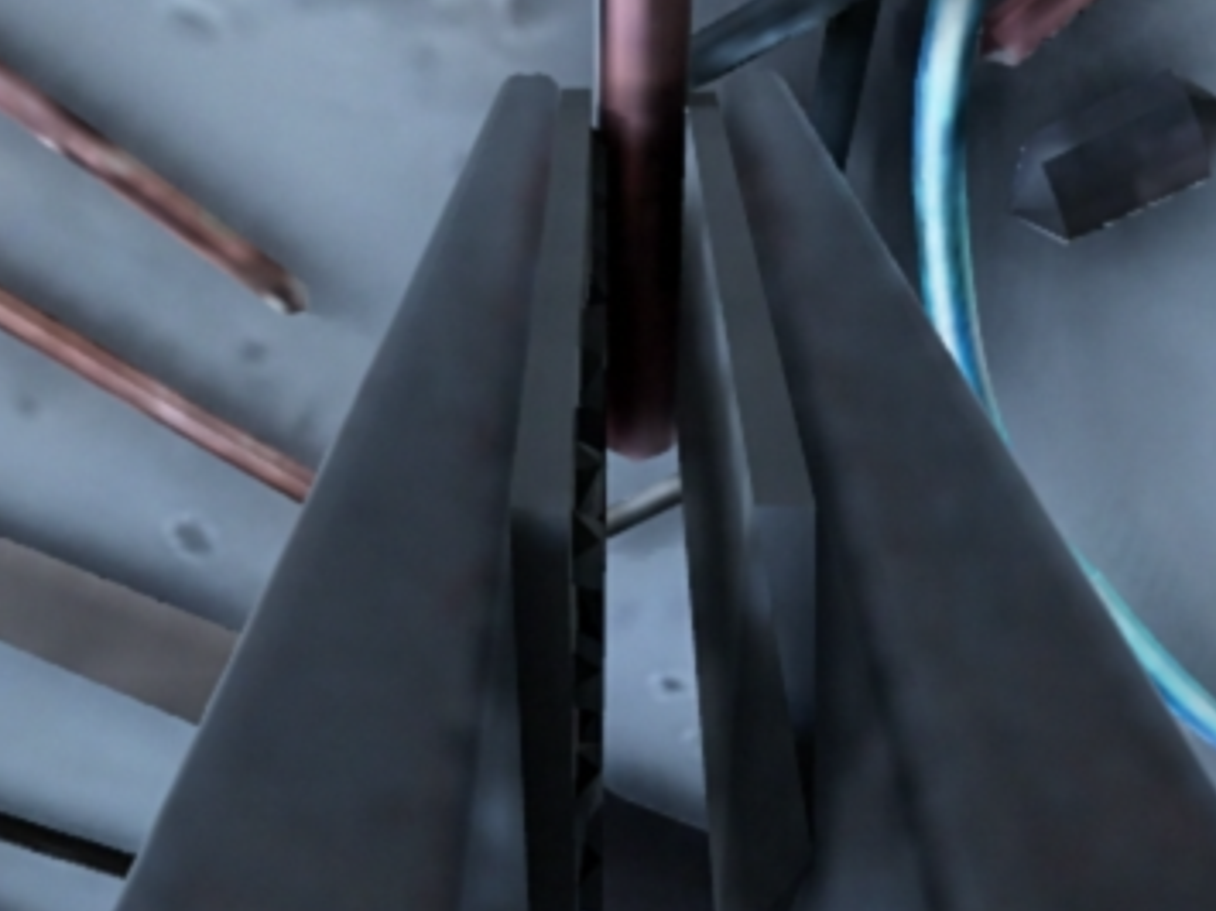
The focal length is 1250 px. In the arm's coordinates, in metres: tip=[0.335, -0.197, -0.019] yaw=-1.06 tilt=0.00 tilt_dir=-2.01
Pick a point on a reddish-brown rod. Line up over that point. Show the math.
Reddish-brown rod: at (1046, 15)
Where the gripper would land: (631, 99)
Error right in the image: about 0.037 m
Error up in the image: about 0.008 m
Image right, in the arm's axes = (cos(yaw), sin(yaw)) = (cos(-1.06), sin(-1.06)) = (0.489, -0.872)
Image up, in the arm's axes = (-sin(yaw), cos(yaw)) = (0.872, 0.489)
Move = error right * image right + error up * image up = 0.037 * (0.489, -0.872) + 0.008 * (0.872, 0.489) = (0.025, -0.028) m
New position = tip + move = (0.335, -0.197) + (0.025, -0.028) = (0.360, -0.225) m
Length of the move = sqrt(0.025^2 + (-0.028)^2) = 0.038 m
Lined up before moving (within 0.02 m)? 0.038 >= 0.02, so no
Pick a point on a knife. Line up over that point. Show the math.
Knife: at (73, 631)
Where the gripper would land: (631, 99)
Error right in the image: about -0.068 m
Error up in the image: about -0.065 m
Image right, in the arm's axes = (cos(yaw), sin(yaw)) = (cos(-1.06), sin(-1.06)) = (0.489, -0.872)
Image up, in the arm's axes = (-sin(yaw), cos(yaw)) = (0.872, 0.489)
Move = error right * image right + error up * image up = -0.068 * (0.489, -0.872) + (-0.065) * (0.872, 0.489) = (-0.090, 0.028) m
New position = tip + move = (0.335, -0.197) + (-0.090, 0.028) = (0.245, -0.169) m
Length of the move = sqrt((-0.090)^2 + 0.028^2) = 0.094 m
Lined up before moving (within 0.02 m)? 0.094 >= 0.02, so no
